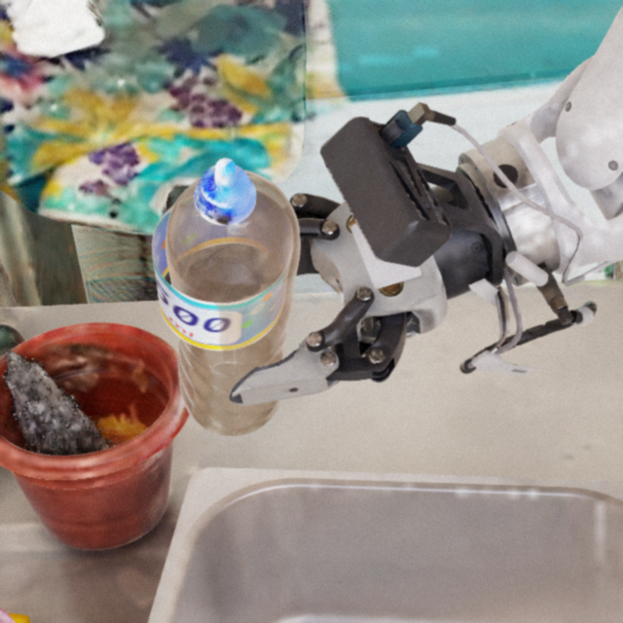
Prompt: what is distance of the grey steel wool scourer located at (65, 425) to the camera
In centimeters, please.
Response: 112.1

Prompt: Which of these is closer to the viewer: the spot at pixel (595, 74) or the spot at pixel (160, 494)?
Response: spot at pixel (595, 74)

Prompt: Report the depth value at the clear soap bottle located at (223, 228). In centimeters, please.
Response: 86.8

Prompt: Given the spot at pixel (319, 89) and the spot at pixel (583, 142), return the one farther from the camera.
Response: spot at pixel (319, 89)

